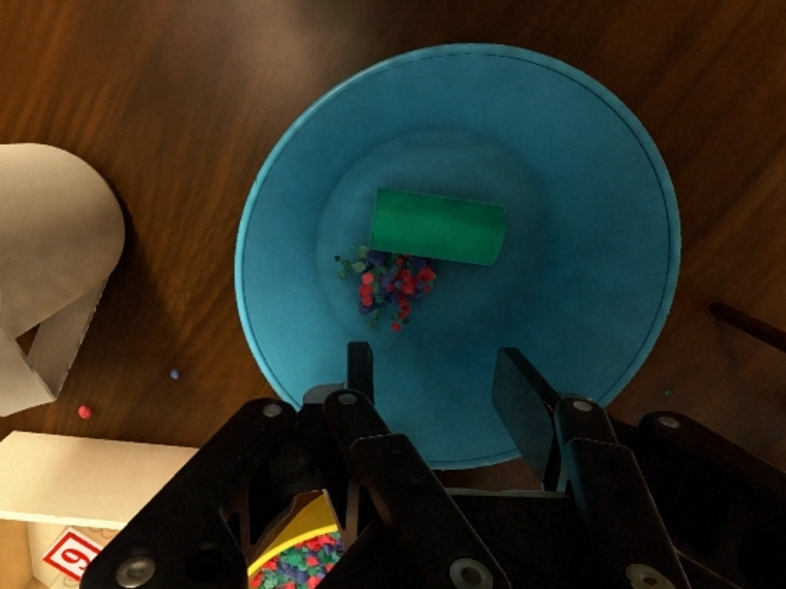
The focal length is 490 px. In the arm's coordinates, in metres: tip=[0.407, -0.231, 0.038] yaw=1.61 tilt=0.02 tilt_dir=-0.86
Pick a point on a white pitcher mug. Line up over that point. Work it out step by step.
White pitcher mug: at (45, 213)
Spot straight below the gripper: (403, 288)
Error right in the image: about -0.147 m
Error up in the image: about 0.042 m
Image right, in the arm's axes = (cos(yaw), sin(yaw)) = (cos(1.61), sin(1.61)) = (-0.039, 0.999)
Image up, in the arm's axes = (-sin(yaw), cos(yaw)) = (-0.999, -0.039)
Move = error right * image right + error up * image up = -0.147 * (-0.039, 0.999) + 0.042 * (-0.999, -0.039) = (-0.036, -0.148) m
New position = tip + move = (0.407, -0.231) + (-0.036, -0.148) = (0.371, -0.379) m
Length of the move = sqrt((-0.036)^2 + (-0.148)^2) = 0.152 m
Lined up before the move (within 0.02 m)? 0.152 >= 0.02, so no
